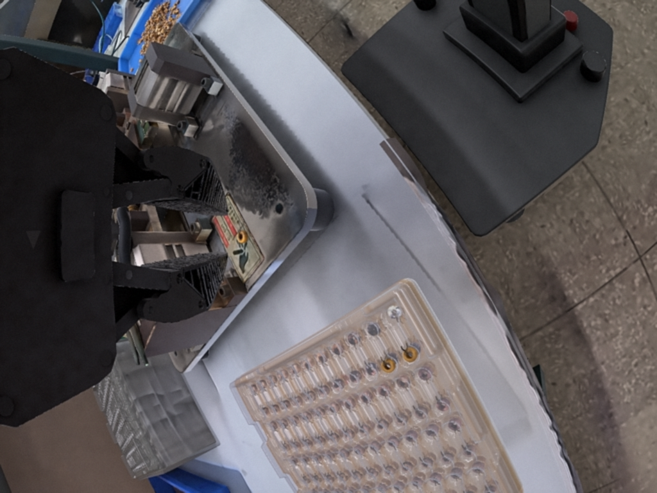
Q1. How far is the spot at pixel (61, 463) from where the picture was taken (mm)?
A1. Approx. 489 mm.

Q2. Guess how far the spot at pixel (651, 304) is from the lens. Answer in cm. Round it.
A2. Approx. 50 cm.

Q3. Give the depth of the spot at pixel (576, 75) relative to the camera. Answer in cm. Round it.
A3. Approx. 41 cm.

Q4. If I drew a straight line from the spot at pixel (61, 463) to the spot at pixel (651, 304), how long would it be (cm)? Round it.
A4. Approx. 178 cm.

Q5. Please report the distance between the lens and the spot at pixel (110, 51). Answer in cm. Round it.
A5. Approx. 76 cm.

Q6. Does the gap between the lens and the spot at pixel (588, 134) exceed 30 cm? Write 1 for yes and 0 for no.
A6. 1

